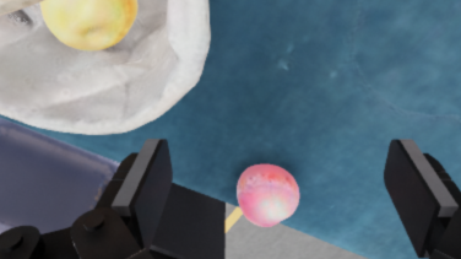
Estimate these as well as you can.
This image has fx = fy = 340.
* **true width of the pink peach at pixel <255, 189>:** 7.3 cm
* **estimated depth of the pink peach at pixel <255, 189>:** 38.9 cm
